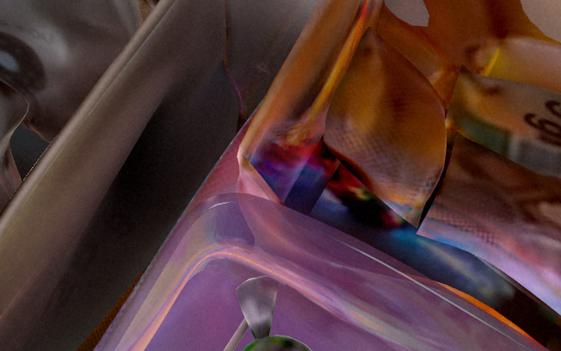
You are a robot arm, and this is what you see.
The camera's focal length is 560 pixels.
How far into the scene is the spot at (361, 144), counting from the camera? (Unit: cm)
19.3 cm.
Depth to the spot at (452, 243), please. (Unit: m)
0.198 m.
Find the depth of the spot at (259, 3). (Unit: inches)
11.1 in.
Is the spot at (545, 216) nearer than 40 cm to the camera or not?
Yes.
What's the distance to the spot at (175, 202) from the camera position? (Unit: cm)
36.3 cm.
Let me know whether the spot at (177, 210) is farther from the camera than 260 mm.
Yes.
